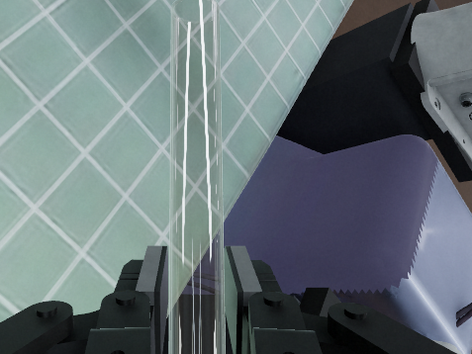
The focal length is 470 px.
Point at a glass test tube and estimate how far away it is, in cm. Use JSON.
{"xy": [203, 191], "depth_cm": 15.8}
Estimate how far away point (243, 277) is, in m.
0.131
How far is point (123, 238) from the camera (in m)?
0.292
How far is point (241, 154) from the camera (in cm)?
37.6
